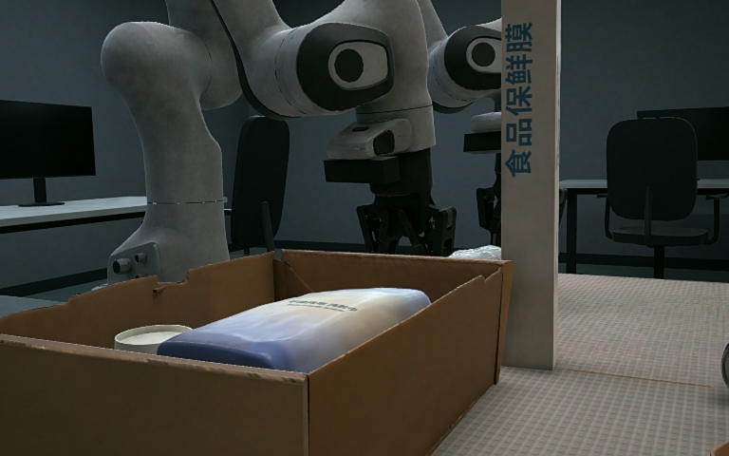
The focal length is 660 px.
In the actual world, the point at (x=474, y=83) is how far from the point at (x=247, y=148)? 187 centimeters
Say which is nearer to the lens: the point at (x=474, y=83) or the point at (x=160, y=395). The point at (x=160, y=395)
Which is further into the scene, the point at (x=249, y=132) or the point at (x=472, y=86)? The point at (x=249, y=132)
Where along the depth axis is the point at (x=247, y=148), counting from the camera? 264 centimeters
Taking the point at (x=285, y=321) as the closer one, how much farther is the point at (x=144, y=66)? 43 centimeters
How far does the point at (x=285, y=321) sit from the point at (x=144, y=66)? 56 centimeters
